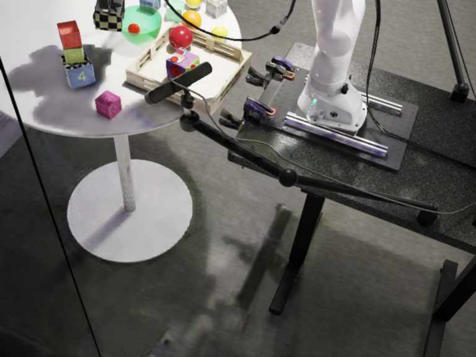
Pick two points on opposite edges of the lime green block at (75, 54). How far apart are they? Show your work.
Actual size ~ 5.6 cm
Edges: (64, 56), (83, 53)
Size in pixels = sqrt((83 - 64)**2 + (56 - 53)**2) = 19 px
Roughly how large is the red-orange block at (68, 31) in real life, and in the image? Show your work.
Actual size ~ 7.5 cm
Edges: (67, 21), (72, 47)
Size in pixels = sqrt((72 - 67)**2 + (47 - 21)**2) = 26 px
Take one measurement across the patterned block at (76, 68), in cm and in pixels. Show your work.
Actual size ~ 8.9 cm
Edges: (64, 72), (93, 64)
Size in pixels = sqrt((93 - 64)**2 + (72 - 64)**2) = 30 px
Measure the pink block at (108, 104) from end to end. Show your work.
Actual size ~ 8.2 cm
Edges: (98, 113), (118, 96)
Size in pixels = sqrt((118 - 98)**2 + (113 - 96)**2) = 26 px
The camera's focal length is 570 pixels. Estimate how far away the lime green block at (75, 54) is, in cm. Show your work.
Depth = focal length * actual size / size in pixels = 570 * 5.6 / 19 = 168.0 cm
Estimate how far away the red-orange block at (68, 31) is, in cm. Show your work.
Depth = focal length * actual size / size in pixels = 570 * 7.5 / 26 = 164.4 cm
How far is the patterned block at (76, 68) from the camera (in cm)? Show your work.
Depth = focal length * actual size / size in pixels = 570 * 8.9 / 30 = 169.1 cm
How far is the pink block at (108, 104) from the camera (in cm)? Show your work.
Depth = focal length * actual size / size in pixels = 570 * 8.2 / 26 = 179.8 cm
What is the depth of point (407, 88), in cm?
197.7
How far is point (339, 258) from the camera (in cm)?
269.5
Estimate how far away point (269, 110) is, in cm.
182.5
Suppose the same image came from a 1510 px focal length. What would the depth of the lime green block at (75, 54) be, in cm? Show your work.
Depth = focal length * actual size / size in pixels = 1510 * 5.6 / 19 = 445.1 cm
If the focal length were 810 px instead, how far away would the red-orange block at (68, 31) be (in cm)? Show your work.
Depth = focal length * actual size / size in pixels = 810 * 7.5 / 26 = 233.7 cm
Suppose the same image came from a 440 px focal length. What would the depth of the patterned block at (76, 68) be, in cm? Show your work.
Depth = focal length * actual size / size in pixels = 440 * 8.9 / 30 = 130.5 cm
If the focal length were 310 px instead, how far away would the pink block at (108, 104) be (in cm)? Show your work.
Depth = focal length * actual size / size in pixels = 310 * 8.2 / 26 = 97.8 cm
